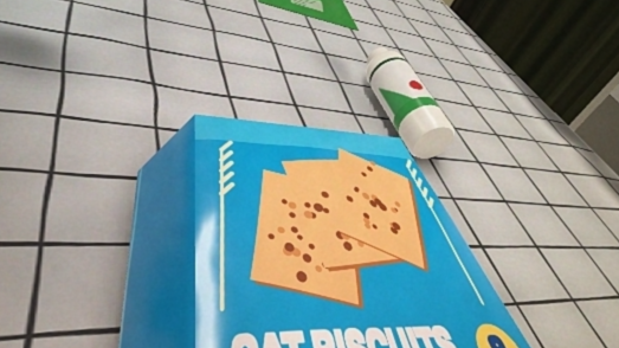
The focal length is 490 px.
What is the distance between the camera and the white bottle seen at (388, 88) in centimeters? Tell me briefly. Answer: About 35.0 centimeters.
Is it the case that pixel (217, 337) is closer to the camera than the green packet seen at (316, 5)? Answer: yes
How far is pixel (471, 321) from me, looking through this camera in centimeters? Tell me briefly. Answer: 18.7 centimeters or so.
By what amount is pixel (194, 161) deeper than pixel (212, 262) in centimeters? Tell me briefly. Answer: Approximately 3.1 centimeters.
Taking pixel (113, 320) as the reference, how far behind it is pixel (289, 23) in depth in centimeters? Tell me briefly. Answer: 23.0 centimeters behind.
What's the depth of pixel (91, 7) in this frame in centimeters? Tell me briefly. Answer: Depth: 31.9 centimeters.
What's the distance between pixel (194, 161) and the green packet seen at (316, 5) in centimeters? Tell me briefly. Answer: roughly 30.1 centimeters
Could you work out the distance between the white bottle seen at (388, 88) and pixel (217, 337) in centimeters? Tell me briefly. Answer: They're about 24.7 centimeters apart.
